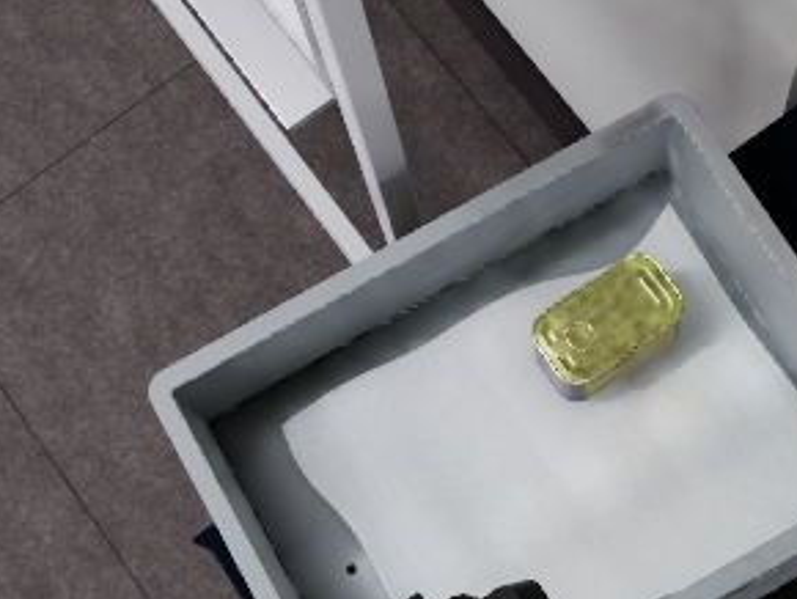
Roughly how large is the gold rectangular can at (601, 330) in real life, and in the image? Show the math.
Actual span ≈ 10.6 cm
Opposite edges: (541, 370), (676, 283)
Span in pixels = √((676 − 541)² + (370 − 283)²) = 161 px
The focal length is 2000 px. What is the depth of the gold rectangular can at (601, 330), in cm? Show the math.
Depth = focal length × actual span / span in pixels = 2000 × 10.6 / 161 = 131.7 cm
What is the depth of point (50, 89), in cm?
226.8
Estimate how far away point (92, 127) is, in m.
2.247
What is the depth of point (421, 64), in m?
2.229
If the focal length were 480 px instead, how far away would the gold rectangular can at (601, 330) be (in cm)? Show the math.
Depth = focal length × actual span / span in pixels = 480 × 10.6 / 161 = 31.6 cm
